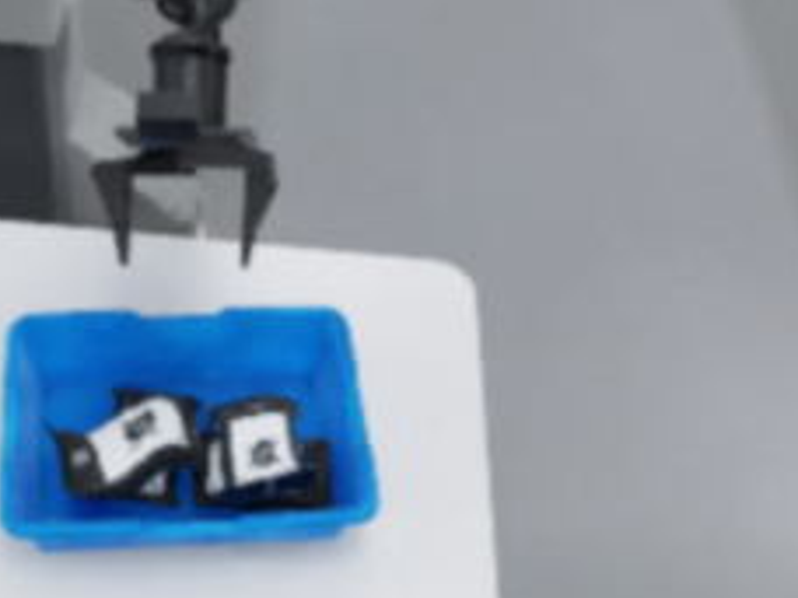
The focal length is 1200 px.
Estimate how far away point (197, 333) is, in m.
1.146
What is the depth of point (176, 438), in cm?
105.6
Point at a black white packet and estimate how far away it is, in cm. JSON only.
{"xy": [152, 449], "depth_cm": 104.4}
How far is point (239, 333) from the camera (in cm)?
115.1
